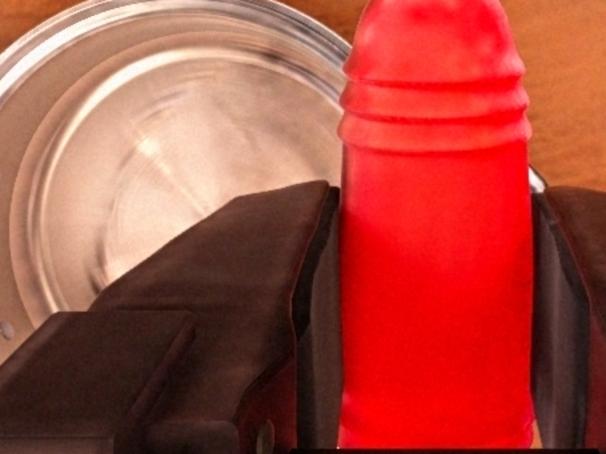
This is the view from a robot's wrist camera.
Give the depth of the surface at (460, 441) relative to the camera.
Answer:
approx. 0.08 m
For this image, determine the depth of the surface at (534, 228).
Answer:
approx. 0.08 m
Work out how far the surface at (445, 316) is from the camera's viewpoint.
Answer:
approx. 0.08 m
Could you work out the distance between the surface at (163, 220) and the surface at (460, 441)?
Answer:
approx. 0.11 m
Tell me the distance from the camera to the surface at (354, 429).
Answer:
approx. 0.09 m
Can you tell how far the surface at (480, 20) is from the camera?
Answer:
approx. 0.07 m
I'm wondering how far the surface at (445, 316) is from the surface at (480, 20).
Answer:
approx. 0.03 m
